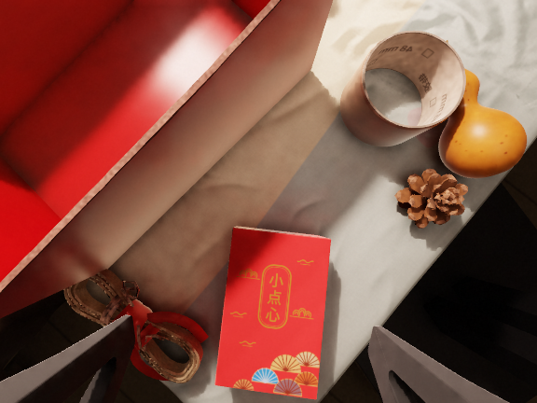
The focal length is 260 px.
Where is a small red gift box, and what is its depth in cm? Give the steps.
Pixel: (284, 354)
Edges: (265, 392), (284, 231)
Size in the image = sqrt((284 - 265)^2 + (392 - 231)^2) = 162 px
True size ≈ 12.1 cm
Depth = focal length * true size / size in the image = 260 * 12.1 / 162 = 19.4 cm
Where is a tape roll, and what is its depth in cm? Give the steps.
Pixel: (425, 59)
Edges: (378, 43), (423, 132)
Size in the image = sqrt((423 - 378)^2 + (132 - 43)^2) = 100 px
True size ≈ 7.8 cm
Depth = focal length * true size / size in the image = 260 * 7.8 / 100 = 20.3 cm
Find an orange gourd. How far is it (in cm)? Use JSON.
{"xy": [493, 151], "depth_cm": 19.0}
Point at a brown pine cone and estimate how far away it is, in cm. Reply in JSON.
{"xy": [432, 197], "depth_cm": 21.1}
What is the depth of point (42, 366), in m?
0.07
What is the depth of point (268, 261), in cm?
19.8
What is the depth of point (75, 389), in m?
0.07
